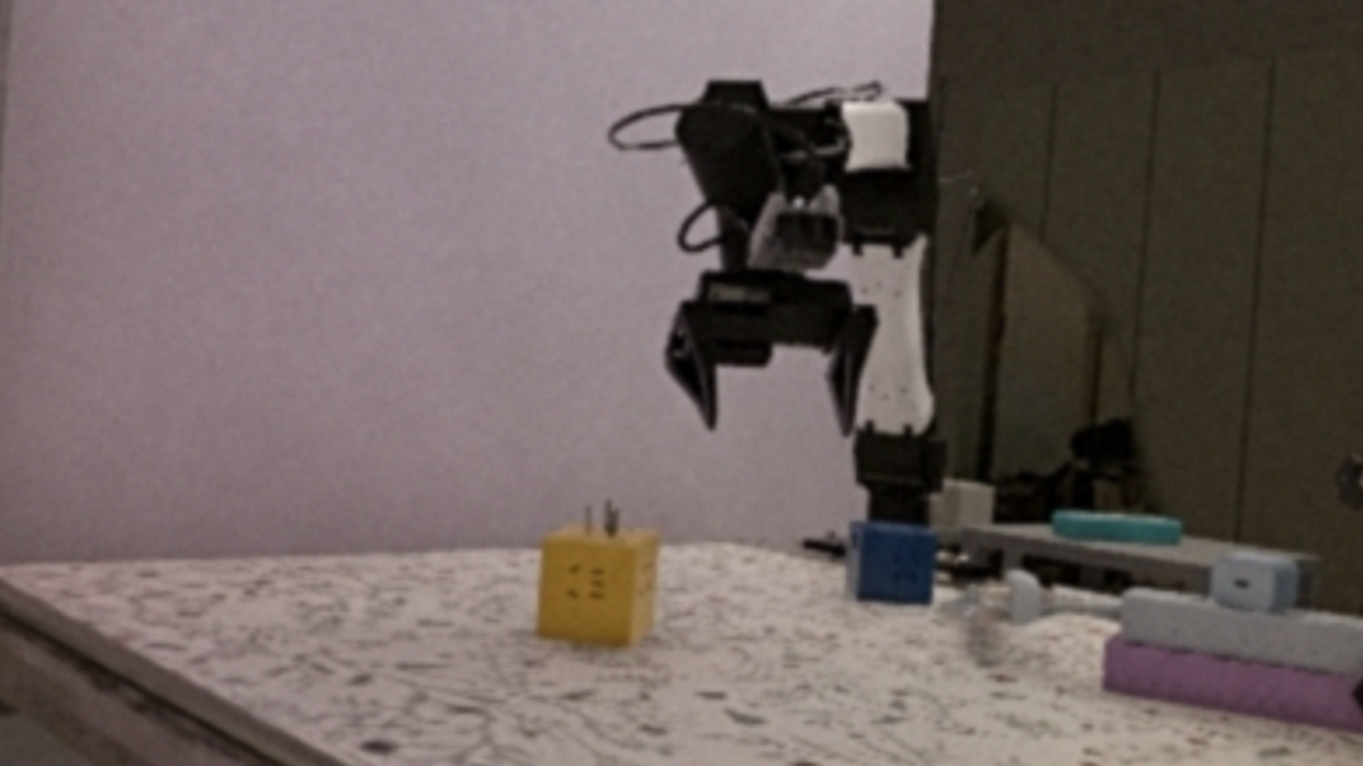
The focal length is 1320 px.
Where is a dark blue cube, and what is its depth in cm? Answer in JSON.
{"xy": [875, 547], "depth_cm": 104.4}
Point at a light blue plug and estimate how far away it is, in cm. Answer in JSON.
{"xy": [1277, 589], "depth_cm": 75.1}
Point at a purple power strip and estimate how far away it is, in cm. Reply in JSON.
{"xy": [1221, 676], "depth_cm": 75.4}
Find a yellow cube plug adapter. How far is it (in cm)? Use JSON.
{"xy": [588, 582], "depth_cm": 78.4}
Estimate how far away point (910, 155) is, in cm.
120.3
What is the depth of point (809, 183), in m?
0.939
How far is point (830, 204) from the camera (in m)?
0.797
